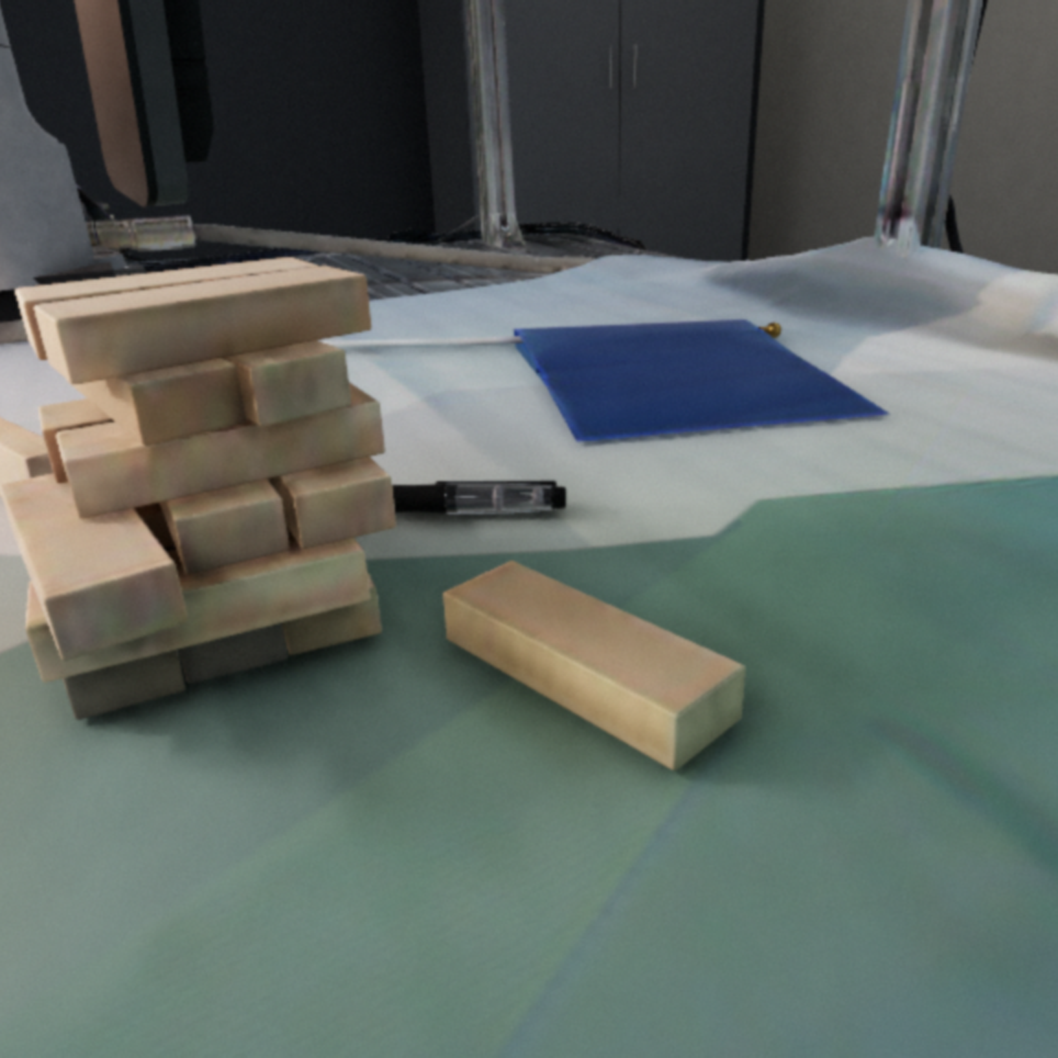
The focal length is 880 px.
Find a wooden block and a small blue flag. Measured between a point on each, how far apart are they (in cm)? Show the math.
Wooden block: pixel (232, 327), depth ≈ 21.1 cm
Small blue flag: pixel (709, 370), depth ≈ 45.0 cm
Offset across the image ≈ 16.9 cm
Depth offset = 45.0 − 21.1 = 23.9 cm
Total distance = √(offset across the image² + depth offset²) = √(16.9² + 23.9²) = 29.3 cm
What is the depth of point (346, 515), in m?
0.218
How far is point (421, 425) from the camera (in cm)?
39.9
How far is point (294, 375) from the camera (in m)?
0.211
